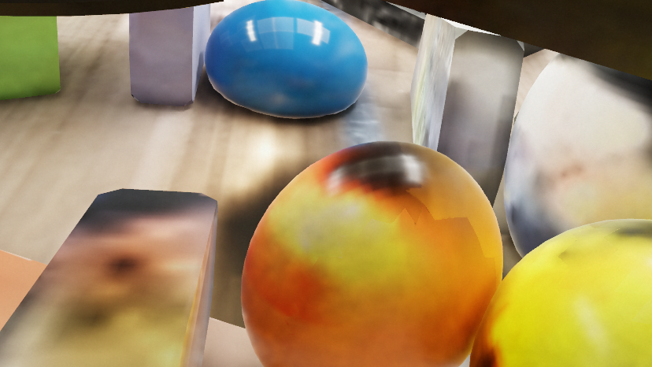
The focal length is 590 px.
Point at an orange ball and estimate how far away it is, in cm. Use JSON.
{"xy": [390, 255], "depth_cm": 11.6}
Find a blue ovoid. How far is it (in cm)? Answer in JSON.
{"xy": [255, 38], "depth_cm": 26.4}
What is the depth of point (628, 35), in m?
0.09
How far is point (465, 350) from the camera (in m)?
0.13
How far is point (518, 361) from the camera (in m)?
0.11
